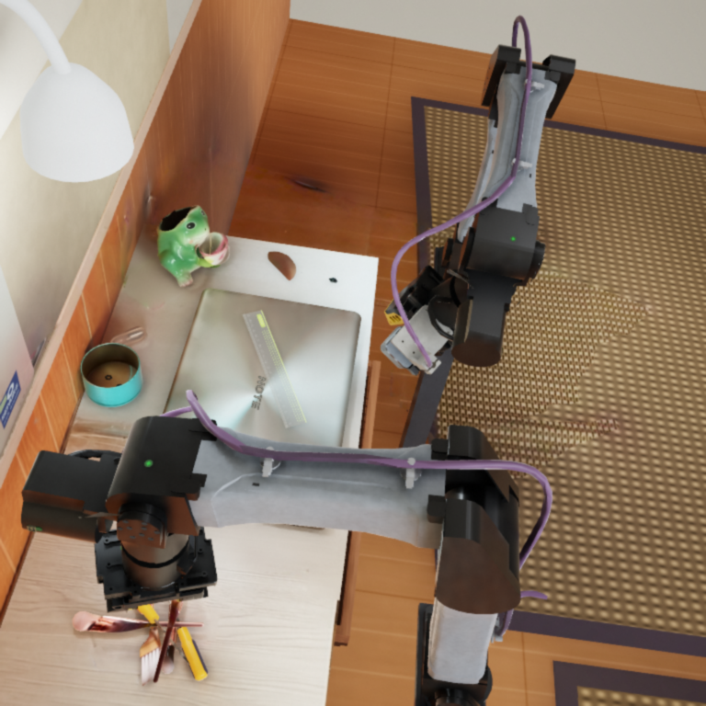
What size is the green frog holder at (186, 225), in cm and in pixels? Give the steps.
Actual span: about 10.2 cm
Opposite edges: (164, 216), (208, 267)
Span in pixels = sqrt((208 - 164)^2 + (267 - 216)^2) = 67 px
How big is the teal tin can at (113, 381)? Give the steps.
Actual span: about 9.0 cm
Opposite edges: (104, 343), (120, 406)
Span in pixels = sqrt((120 - 104)^2 + (406 - 343)^2) = 65 px
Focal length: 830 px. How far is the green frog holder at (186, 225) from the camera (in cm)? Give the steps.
Distance from the camera = focal length * actual span / span in pixels = 830 * 10.2 / 67 = 126.4 cm
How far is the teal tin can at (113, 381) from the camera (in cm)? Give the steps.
Distance from the camera = focal length * actual span / span in pixels = 830 * 9.0 / 65 = 114.9 cm
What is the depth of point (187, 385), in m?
1.140
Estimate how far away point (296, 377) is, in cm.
116.9
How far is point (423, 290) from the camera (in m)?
1.047
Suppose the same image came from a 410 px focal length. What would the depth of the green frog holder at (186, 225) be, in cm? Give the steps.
Distance from the camera = focal length * actual span / span in pixels = 410 * 10.2 / 67 = 62.4 cm
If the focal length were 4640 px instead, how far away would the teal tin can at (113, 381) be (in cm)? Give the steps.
Distance from the camera = focal length * actual span / span in pixels = 4640 * 9.0 / 65 = 642.5 cm
